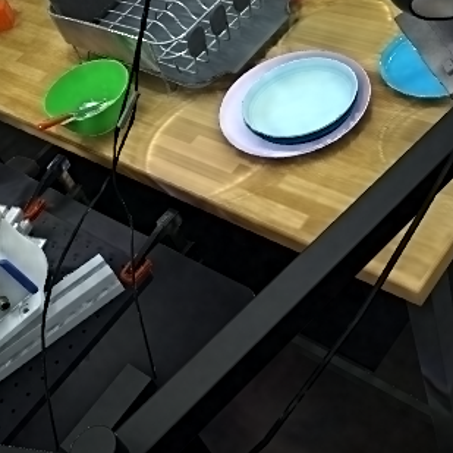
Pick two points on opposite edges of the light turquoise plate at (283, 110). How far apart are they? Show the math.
Real size ~ 18.7 cm
Edge pixels: (242, 117), (356, 79)
Size in pixels = sqrt((356 - 242)**2 + (117 - 79)**2) = 120 px
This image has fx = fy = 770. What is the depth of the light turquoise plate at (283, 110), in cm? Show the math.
Distance = focal length * real size / size in pixels = 770 * 18.7 / 120 = 120.0 cm
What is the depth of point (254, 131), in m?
1.191
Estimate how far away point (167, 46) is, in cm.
141.8
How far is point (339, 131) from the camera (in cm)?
116.3
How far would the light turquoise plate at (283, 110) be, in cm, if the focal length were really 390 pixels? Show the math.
Distance = focal length * real size / size in pixels = 390 * 18.7 / 120 = 60.8 cm
